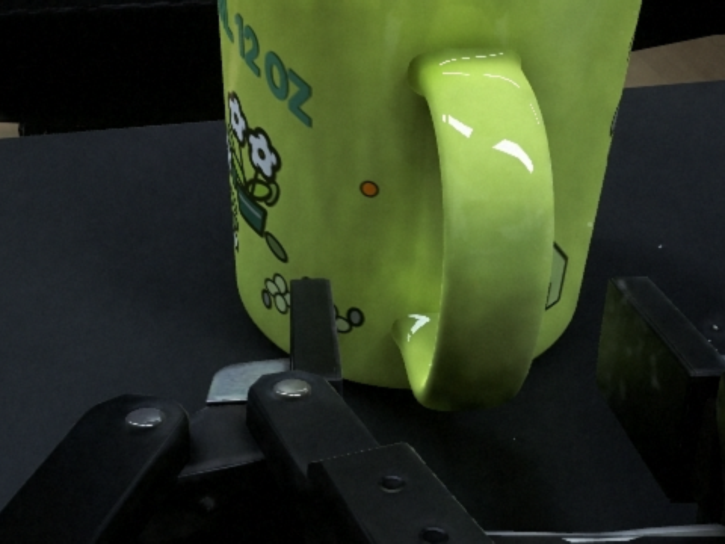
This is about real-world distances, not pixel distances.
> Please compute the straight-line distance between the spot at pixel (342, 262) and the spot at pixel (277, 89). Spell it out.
thirty-seven millimetres
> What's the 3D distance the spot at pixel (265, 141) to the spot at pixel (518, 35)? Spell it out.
fifty-four millimetres
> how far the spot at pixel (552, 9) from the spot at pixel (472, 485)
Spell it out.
ninety-two millimetres
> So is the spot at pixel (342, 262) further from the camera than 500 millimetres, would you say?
no
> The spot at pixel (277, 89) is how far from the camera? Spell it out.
one hundred eighty-six millimetres
